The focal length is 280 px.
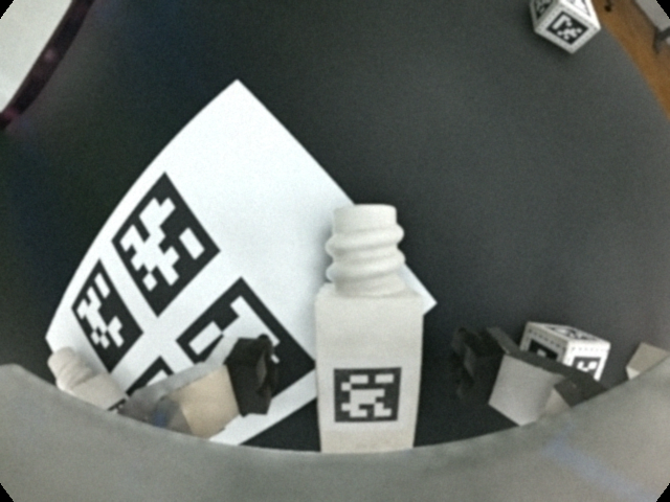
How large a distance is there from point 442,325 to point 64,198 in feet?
0.71

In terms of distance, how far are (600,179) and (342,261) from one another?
5.63 inches

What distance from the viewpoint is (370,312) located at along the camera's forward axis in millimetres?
74

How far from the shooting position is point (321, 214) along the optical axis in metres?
0.10

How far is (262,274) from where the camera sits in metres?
0.11

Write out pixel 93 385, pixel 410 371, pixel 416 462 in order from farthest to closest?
pixel 93 385, pixel 410 371, pixel 416 462

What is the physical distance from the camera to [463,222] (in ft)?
0.33

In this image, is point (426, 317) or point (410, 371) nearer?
point (410, 371)

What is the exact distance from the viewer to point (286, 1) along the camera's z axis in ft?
0.34

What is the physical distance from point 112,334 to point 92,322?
18 mm

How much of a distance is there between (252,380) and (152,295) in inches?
3.06

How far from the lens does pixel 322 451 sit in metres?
0.08

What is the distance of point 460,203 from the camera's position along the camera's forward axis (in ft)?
0.33

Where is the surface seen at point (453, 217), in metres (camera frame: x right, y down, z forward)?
(0.046, -0.013, 0.102)

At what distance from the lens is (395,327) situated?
73mm

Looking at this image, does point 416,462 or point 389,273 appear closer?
point 416,462

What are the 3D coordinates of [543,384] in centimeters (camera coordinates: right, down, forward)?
(5.1, 3.2, 5.0)
